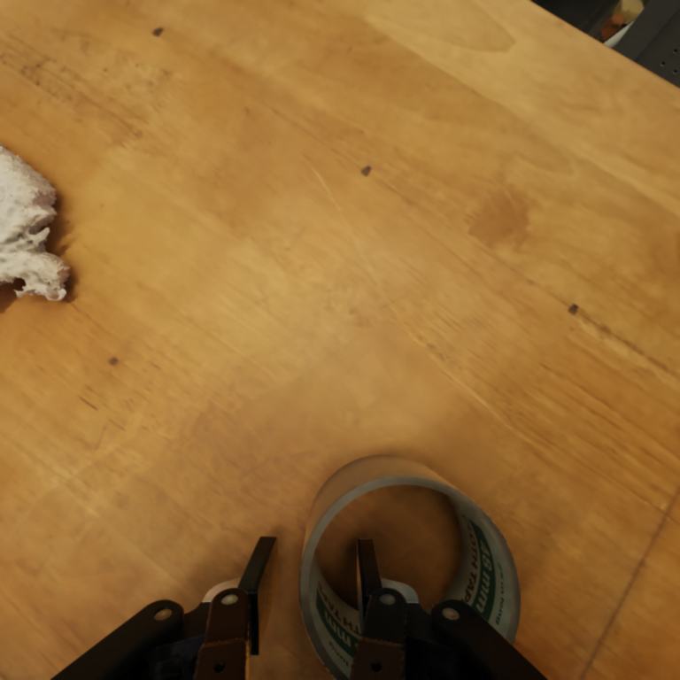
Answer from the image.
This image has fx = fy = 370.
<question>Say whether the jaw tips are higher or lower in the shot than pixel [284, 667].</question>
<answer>Higher</answer>
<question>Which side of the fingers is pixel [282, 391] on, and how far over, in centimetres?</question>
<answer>2.0 centimeters to the left</answer>
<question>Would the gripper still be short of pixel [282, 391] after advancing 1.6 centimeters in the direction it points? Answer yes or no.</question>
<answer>Yes</answer>
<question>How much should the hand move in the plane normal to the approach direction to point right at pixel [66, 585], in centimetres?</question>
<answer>12.0 centimeters to the left, 2.1 centimeters down</answer>
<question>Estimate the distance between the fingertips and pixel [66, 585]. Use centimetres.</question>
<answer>12.3 centimeters</answer>
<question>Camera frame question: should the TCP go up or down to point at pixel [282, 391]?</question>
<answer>Up</answer>
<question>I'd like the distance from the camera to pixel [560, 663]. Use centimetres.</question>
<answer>17.0 centimeters</answer>
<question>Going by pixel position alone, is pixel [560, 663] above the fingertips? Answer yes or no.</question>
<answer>No</answer>
